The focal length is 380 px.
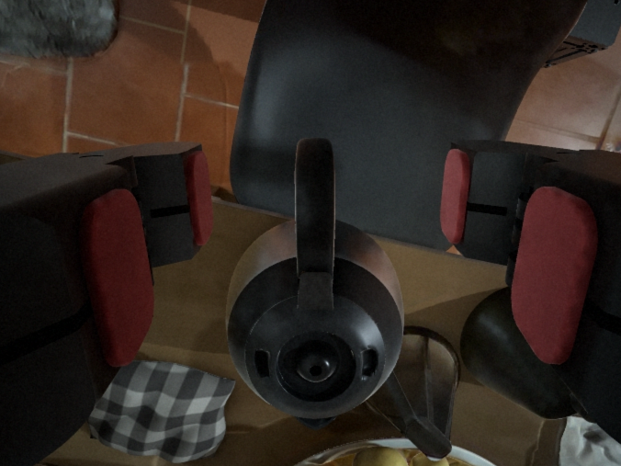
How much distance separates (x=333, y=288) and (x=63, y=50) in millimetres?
1066

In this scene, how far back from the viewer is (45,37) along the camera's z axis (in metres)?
0.953

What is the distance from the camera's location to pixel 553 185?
80mm

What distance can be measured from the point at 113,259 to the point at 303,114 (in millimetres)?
544

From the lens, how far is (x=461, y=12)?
0.524 meters

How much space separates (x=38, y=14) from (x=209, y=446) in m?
1.076

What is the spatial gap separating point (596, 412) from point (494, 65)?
23.20 inches

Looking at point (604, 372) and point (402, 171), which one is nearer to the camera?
point (604, 372)

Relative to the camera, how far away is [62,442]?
0.065 m

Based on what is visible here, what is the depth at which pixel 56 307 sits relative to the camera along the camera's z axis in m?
0.061

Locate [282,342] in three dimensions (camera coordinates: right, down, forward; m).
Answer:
(-0.016, 0.065, 0.225)

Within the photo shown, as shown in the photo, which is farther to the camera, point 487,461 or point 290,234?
point 487,461

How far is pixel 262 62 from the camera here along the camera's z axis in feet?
1.781

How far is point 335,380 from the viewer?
0.778ft

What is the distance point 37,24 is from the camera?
951 millimetres

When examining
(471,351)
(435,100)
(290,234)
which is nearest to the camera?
(290,234)

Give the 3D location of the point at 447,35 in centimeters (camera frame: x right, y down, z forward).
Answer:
(19.9, -28.4, 55.2)
